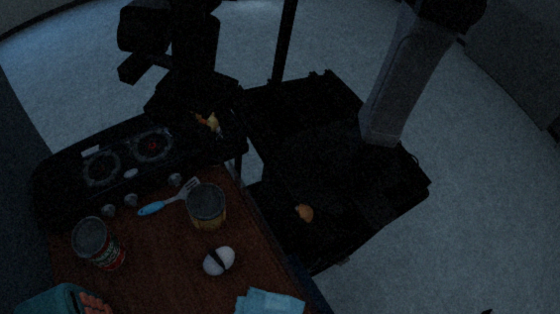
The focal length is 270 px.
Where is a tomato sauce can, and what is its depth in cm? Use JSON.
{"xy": [111, 256], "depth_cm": 34.6}
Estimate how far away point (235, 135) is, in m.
0.51
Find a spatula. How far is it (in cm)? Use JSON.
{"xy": [155, 206], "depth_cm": 44.2}
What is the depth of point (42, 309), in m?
0.20
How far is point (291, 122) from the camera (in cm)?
66.9
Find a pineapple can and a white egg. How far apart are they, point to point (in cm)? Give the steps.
Pineapple can: at (211, 212), depth ≈ 41.2 cm
White egg: at (213, 259), depth ≈ 38.2 cm
Offset in the image plane ≈ 6.8 cm
Depth offset = 41.2 − 38.2 = 3.0 cm
Distance = √(offset in the image plane² + depth offset²) = √(6.8² + 3.0²) = 7.4 cm
